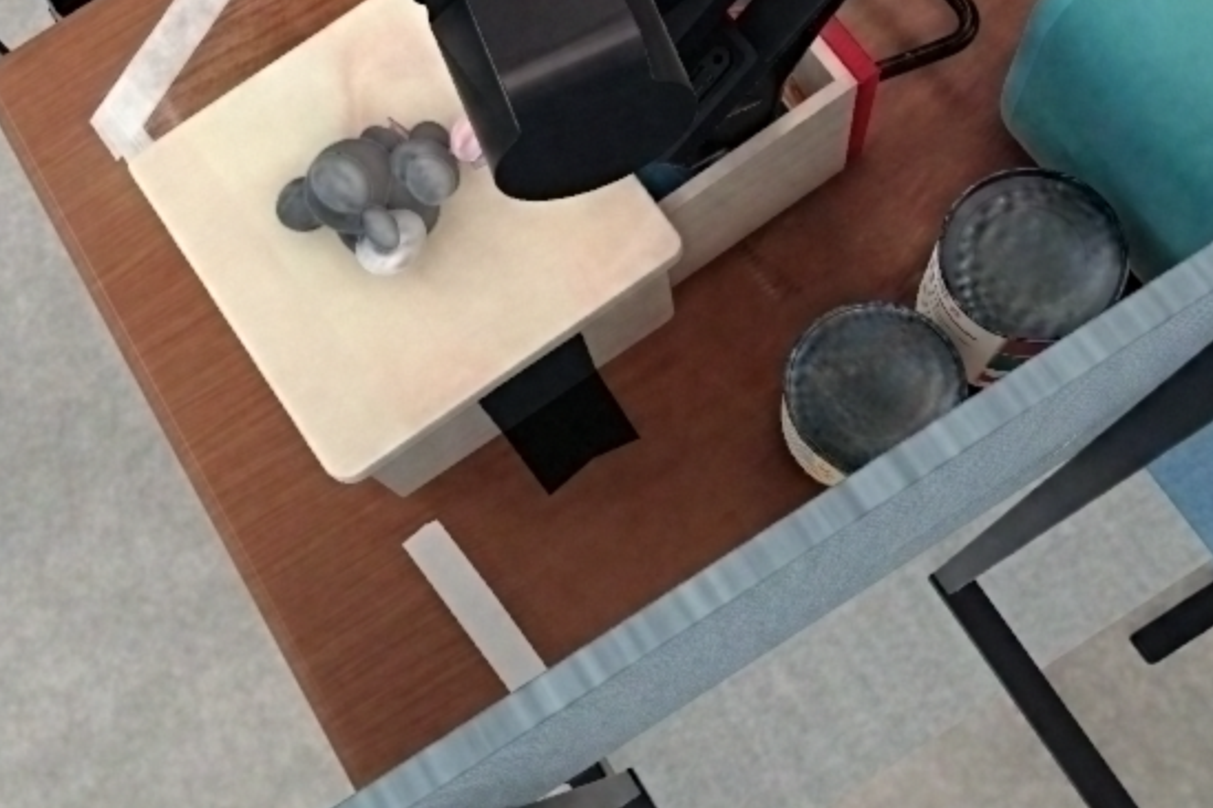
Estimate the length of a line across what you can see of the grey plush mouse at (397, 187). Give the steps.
Real size ≈ 4.5 cm
Edge pixels: (334, 141), (439, 217)
Apparent size = √((439 − 334)² + (217 − 141)²) = 130 px
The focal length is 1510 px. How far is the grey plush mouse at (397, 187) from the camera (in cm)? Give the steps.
Distance = focal length × real size / apparent size = 1510 × 4.5 / 130 = 52.3 cm
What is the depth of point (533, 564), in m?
0.605
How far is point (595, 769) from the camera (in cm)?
119.0
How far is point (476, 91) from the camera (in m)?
0.389
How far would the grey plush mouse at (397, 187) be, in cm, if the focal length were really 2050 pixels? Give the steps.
Distance = focal length × real size / apparent size = 2050 × 4.5 / 130 = 71.0 cm
